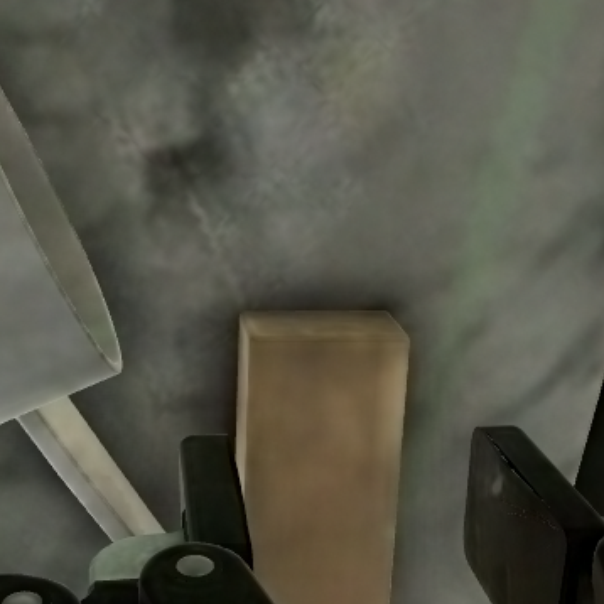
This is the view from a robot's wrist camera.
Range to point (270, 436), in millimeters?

Looks like 180 mm.

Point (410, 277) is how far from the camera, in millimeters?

193 mm.

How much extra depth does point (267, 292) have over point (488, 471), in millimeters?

Roughly 25 mm farther from the camera.

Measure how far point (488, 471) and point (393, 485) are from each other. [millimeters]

That's roughly 24 mm.

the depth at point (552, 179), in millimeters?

Roughly 192 mm.

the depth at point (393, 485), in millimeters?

Approximately 185 mm.

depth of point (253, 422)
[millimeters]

The depth is 179 mm.

